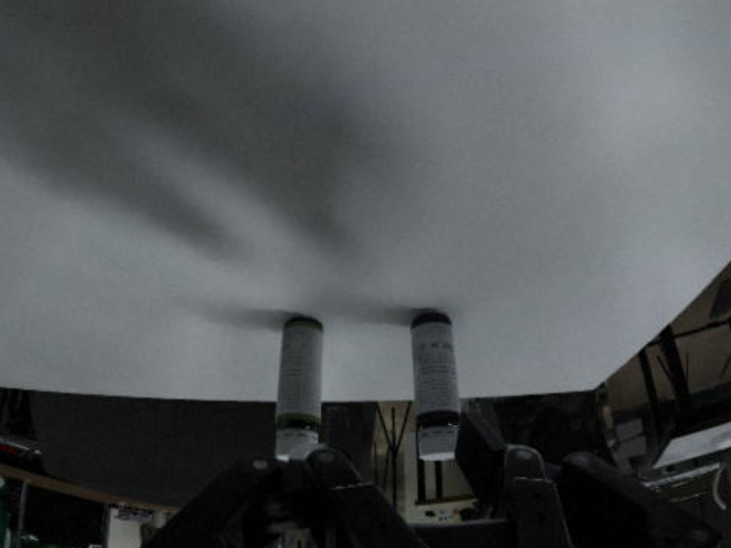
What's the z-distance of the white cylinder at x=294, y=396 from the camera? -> 217 millimeters
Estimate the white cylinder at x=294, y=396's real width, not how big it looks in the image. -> 23 millimeters
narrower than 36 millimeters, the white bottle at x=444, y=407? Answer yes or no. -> yes
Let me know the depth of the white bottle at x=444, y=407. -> 206 millimeters
